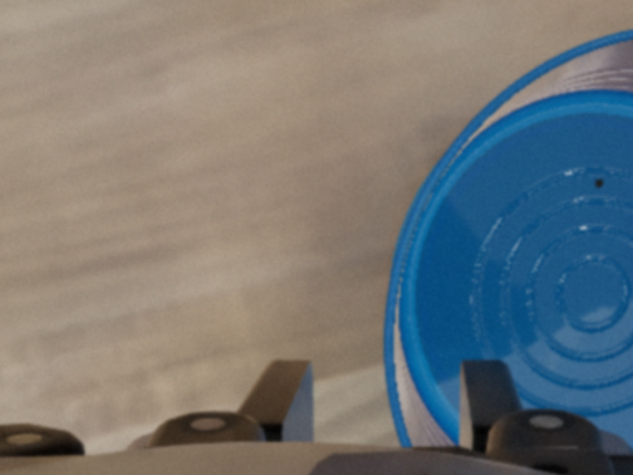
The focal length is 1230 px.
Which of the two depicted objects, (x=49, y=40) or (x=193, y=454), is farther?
(x=49, y=40)

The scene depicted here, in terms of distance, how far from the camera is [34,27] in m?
0.259

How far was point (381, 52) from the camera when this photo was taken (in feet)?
0.890

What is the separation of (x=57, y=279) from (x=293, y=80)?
0.066 m

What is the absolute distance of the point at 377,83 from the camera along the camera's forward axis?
0.272 m

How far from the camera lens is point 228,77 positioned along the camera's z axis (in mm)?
267

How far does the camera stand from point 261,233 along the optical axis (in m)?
0.272

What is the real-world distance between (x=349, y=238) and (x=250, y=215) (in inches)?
0.90

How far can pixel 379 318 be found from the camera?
0.279m

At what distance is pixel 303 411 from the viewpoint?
166 mm

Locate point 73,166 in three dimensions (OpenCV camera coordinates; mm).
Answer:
(-51, -15, 264)

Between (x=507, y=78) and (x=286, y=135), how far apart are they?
5.2 centimetres

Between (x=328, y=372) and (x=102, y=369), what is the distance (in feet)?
0.162

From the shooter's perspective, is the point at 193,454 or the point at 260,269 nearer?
the point at 193,454

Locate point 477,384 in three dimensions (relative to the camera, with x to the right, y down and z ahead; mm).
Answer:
(21, 19, 160)

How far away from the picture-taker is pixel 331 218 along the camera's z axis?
274 millimetres

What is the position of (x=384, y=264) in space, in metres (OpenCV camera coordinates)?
(0.015, 0.006, 0.277)

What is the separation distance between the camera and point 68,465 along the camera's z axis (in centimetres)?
4.1

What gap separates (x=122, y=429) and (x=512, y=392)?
136 mm

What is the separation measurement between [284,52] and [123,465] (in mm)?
233
